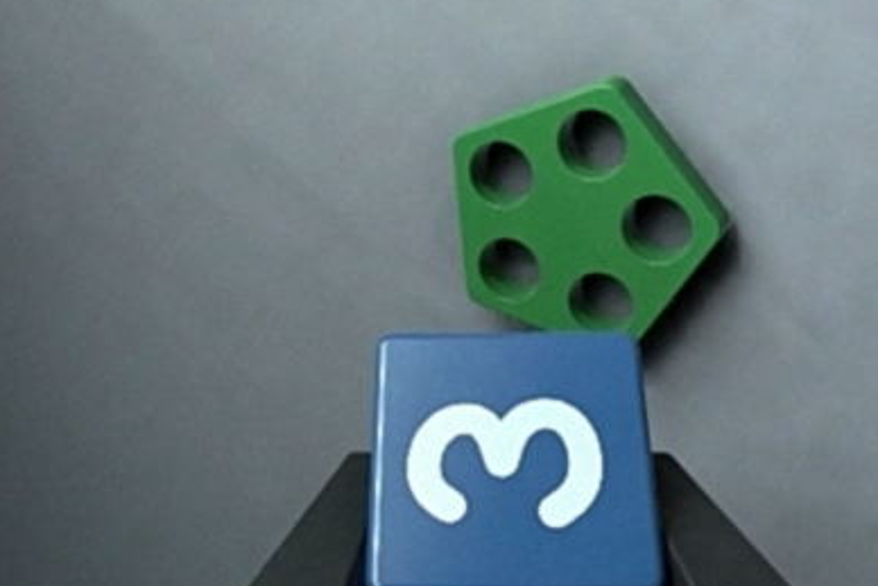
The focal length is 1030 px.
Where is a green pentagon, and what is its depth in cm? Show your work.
Pixel: (566, 191)
Endpoints: (495, 118), (653, 325)
Span in the image = √((653 − 495)² + (325 − 118)²) = 260 px
Physical span ≈ 4.8 cm
Depth = focal length × physical span ÷ span in the image = 1030 × 4.8 ÷ 260 = 19.0 cm
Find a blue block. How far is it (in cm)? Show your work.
Pixel: (553, 532)
Endpoints: (369, 497), (655, 497)
Span in the image = 655 − 369 = 286 px
Physical span ≈ 2.9 cm
Depth = focal length × physical span ÷ span in the image = 1030 × 2.9 ÷ 286 = 10.4 cm
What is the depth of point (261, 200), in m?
0.230
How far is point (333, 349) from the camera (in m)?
0.236
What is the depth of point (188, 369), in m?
0.258
